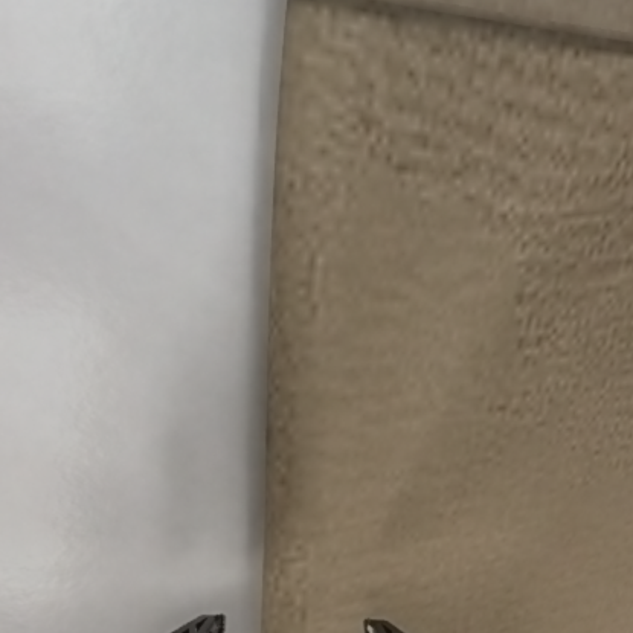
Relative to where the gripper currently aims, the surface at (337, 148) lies 0.8cm right and 9.2cm up.
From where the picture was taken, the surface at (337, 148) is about 6.9cm away.
